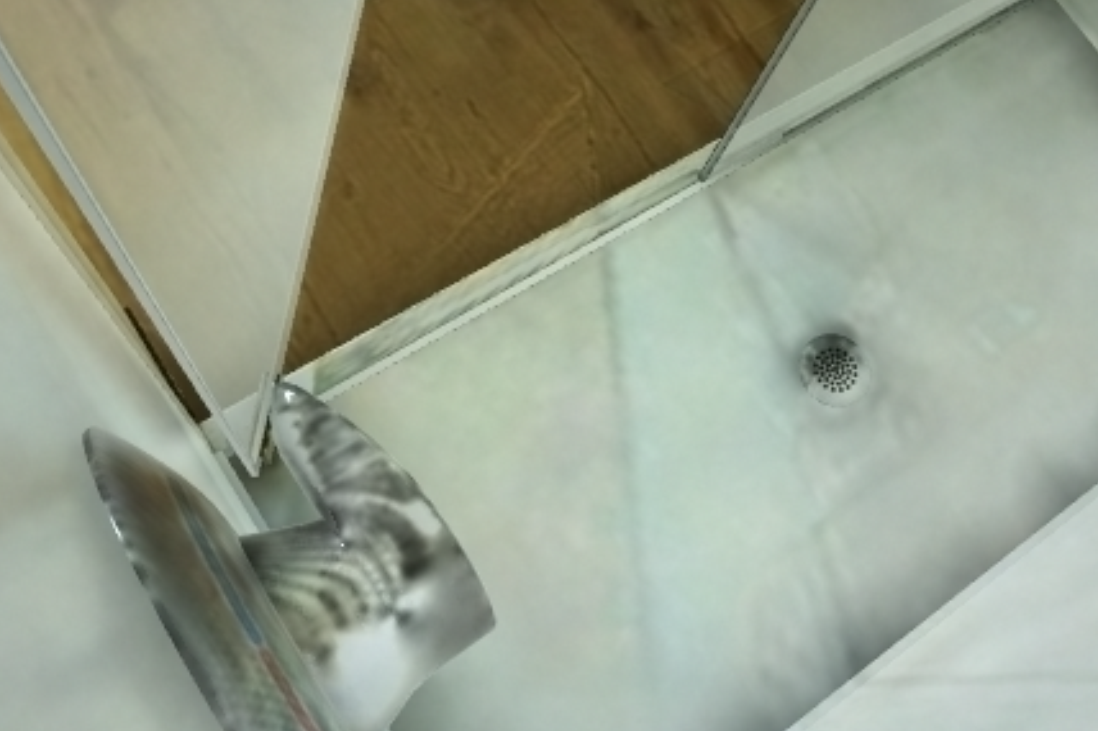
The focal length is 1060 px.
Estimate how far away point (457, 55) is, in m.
1.574
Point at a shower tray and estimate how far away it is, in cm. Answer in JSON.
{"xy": [999, 293], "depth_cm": 159.6}
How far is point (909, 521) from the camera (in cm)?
146.0
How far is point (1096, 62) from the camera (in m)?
1.764
